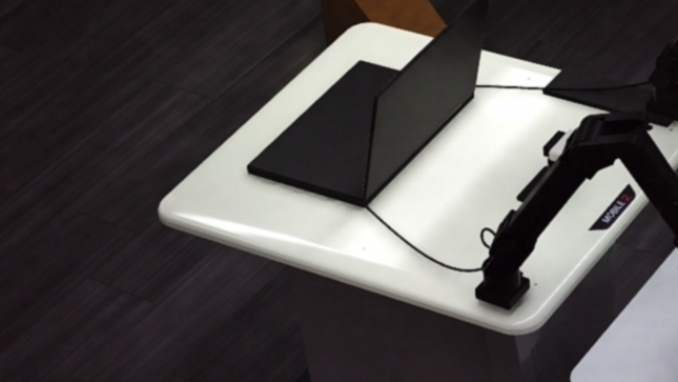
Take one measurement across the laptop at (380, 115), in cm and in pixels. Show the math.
True size ≈ 45.7 cm
Endpoints: (302, 189), (486, 17)
Apparent size = √((486 − 302)² + (189 − 17)²) = 252 px
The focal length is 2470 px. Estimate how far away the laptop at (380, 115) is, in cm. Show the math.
Distance from the camera = focal length × true size / apparent size = 2470 × 45.7 / 252 = 447.9 cm
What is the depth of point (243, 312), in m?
5.395
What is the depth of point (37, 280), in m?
5.568
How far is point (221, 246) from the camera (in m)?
5.599
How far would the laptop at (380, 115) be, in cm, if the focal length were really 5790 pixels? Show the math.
Distance from the camera = focal length × true size / apparent size = 5790 × 45.7 / 252 = 1050.0 cm
